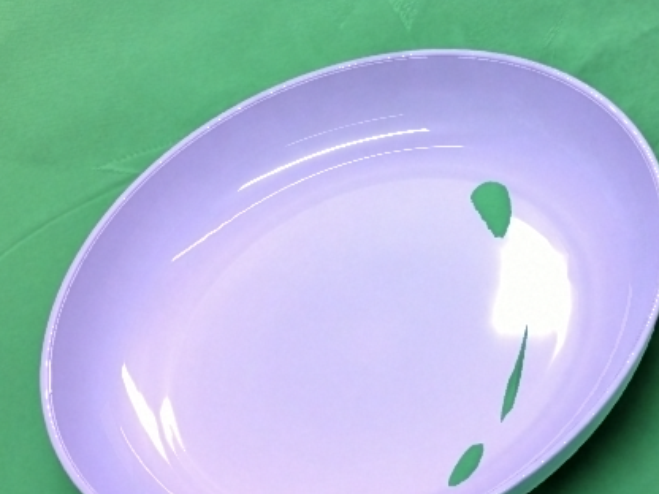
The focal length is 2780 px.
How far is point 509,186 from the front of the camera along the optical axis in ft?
2.855

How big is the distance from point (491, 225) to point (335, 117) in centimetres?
7.2

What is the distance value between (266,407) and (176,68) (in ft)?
0.560

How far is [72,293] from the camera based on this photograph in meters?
0.871

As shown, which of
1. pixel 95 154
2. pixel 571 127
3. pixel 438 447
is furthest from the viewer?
pixel 95 154

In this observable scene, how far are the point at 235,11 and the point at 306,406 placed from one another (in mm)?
193

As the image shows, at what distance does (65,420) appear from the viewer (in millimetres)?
840

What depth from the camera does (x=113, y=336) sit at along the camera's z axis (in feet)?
2.872

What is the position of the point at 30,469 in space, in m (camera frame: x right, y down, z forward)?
(-0.092, 0.069, 0.864)

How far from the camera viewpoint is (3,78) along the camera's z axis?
997mm

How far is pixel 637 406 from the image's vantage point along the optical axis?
799 mm

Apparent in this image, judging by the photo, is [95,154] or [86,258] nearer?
[86,258]

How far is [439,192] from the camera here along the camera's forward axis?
2.886 feet

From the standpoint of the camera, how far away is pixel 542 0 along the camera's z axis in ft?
3.039

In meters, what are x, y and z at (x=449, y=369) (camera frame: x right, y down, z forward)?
(0.036, 0.037, 0.828)

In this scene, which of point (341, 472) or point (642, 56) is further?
point (642, 56)

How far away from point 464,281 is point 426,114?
0.227 feet
